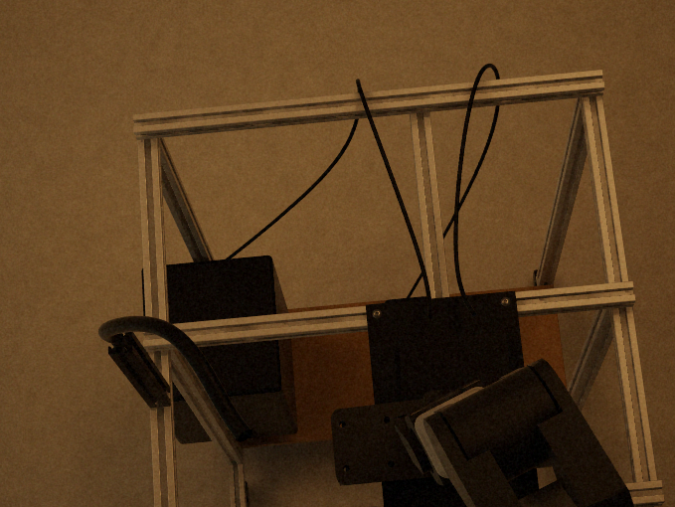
(1) distance from the surface at [357, 157] to the surface at [296, 358] (feet)? Use a full sentence.
Solution: Going straight from the surface at [357, 157] to the surface at [296, 358] covers 1.1ft.
(2) Work out how far the surface at [335, 215] is from the camera's viewpoint. In feet, please. Use a full sentence.
Solution: In camera coordinates, the surface at [335, 215] has a depth of 7.7ft.
(3) delta depth the surface at [79, 387] vs the surface at [273, 380] (feet)? Use a full sentence.
Solution: The extra depth of the surface at [79, 387] over the surface at [273, 380] is 1.2ft.
(4) Tell me which of the surface at [357, 157] and the surface at [221, 445] sits nearer to the lens. Use a full sentence.
Solution: Of the surface at [357, 157] and the surface at [221, 445], the shallower in depth is the surface at [221, 445].
(5) is the surface at [545, 19] closer than 3.2ft to the camera
(Y/N)
Solution: N
(6) From the viewpoint of this shot, is the surface at [296, 358] under 5ft away? (Y/N)
Solution: N
(7) Please determine how far apart the surface at [335, 215] and the surface at [79, 387] are. In feet, please. Use a full sentence.
Solution: Measured point to point, the surface at [335, 215] and the surface at [79, 387] are 1.4ft apart.
